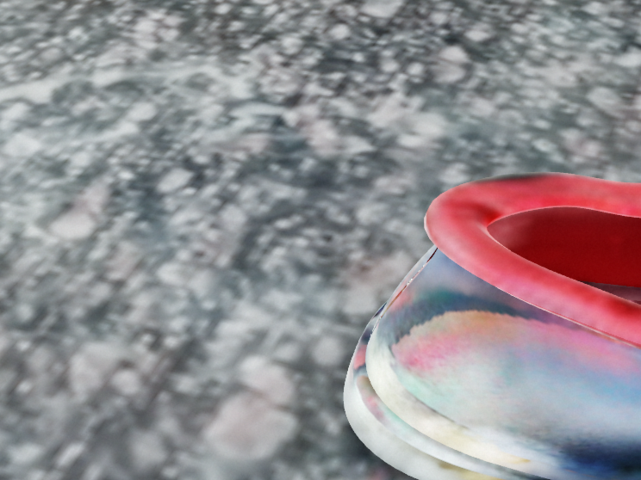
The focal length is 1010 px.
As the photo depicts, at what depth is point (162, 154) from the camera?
0.42 metres

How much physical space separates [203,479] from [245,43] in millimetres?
260

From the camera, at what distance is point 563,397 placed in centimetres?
23.7

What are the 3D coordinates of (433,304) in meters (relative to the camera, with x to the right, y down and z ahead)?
(0.028, 0.016, 0.249)

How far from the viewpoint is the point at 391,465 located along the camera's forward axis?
0.29m

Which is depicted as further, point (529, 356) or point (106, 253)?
point (106, 253)

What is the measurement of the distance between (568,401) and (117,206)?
21.8cm

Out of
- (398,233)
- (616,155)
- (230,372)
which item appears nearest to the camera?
(230,372)

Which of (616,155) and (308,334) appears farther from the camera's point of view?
(616,155)

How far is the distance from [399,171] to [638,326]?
18.6 cm

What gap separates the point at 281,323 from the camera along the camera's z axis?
0.34 metres

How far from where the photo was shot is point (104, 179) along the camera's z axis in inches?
16.27

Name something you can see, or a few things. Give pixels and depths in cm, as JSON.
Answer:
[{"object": "blue sneaker", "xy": [573, 333], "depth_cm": 23.0}]

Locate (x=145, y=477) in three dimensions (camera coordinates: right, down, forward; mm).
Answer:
(-51, 69, 294)

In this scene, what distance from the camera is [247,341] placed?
335 mm

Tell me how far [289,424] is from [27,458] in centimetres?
7.9

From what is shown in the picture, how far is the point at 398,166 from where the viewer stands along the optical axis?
0.41m

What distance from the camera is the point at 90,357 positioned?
1.097ft
